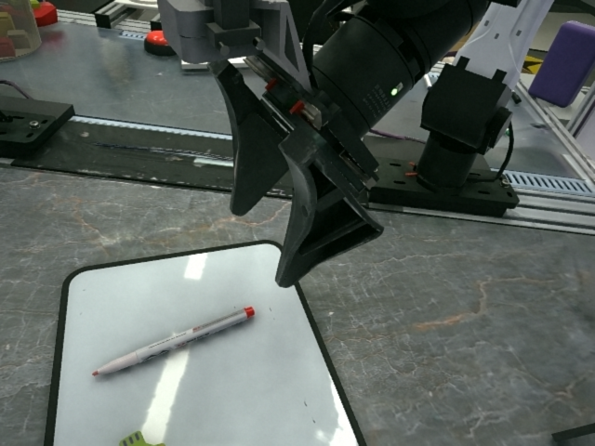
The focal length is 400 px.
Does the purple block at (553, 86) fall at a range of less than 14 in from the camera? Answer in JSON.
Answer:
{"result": false}
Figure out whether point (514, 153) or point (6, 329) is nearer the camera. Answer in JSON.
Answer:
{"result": "point (6, 329)"}
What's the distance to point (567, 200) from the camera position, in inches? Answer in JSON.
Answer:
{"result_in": 22.8}
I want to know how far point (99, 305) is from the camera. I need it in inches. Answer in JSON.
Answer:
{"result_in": 13.9}
